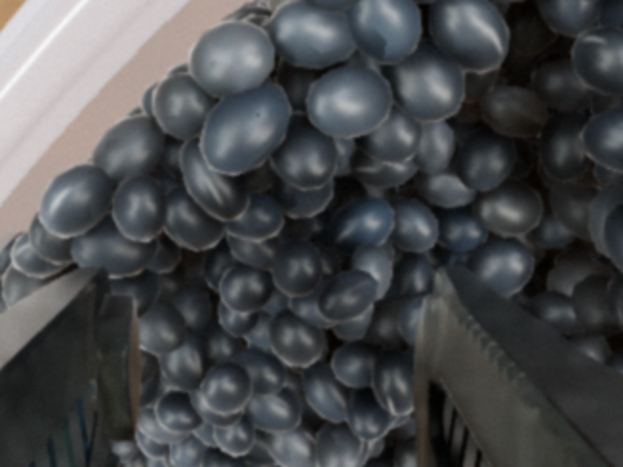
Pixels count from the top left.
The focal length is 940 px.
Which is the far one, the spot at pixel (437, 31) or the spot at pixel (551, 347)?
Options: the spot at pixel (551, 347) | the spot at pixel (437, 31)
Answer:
the spot at pixel (437, 31)
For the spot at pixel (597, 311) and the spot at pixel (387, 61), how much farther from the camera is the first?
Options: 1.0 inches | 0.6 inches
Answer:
1.0 inches
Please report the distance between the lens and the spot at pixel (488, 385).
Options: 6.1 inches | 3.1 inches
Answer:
3.1 inches
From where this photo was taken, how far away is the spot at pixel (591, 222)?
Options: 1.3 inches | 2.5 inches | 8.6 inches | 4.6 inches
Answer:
4.6 inches
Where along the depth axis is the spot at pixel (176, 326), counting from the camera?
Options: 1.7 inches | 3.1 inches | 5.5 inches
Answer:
5.5 inches
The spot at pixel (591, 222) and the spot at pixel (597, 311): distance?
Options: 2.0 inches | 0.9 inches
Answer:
0.9 inches
